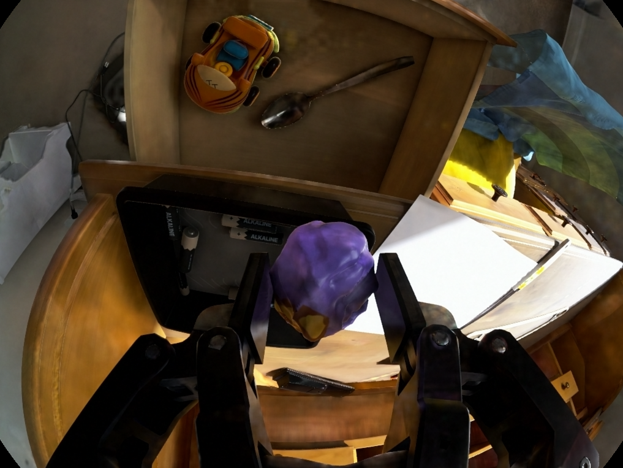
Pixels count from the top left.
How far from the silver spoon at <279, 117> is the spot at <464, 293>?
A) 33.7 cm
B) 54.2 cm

A)

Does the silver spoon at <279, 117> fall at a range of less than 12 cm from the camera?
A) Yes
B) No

B)

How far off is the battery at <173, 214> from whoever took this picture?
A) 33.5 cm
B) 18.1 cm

B)

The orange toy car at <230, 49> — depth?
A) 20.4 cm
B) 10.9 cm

A)

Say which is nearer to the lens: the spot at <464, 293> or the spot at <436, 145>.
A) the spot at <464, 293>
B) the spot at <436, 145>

B)

